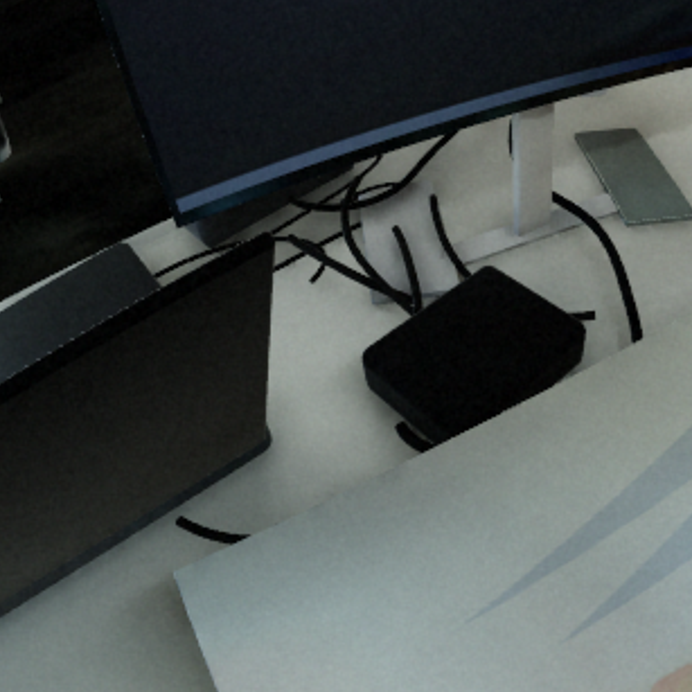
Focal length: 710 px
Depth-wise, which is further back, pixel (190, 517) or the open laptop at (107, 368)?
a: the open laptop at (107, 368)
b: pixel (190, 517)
b
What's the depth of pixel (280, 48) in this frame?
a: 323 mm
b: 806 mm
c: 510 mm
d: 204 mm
a
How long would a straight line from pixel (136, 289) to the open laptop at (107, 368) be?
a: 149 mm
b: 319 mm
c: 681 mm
b
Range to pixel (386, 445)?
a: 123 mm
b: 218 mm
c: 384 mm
c
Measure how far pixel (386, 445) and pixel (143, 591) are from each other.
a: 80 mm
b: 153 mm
b
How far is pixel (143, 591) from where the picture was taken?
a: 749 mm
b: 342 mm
b
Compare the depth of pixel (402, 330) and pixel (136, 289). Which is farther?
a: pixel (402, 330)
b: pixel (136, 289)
b
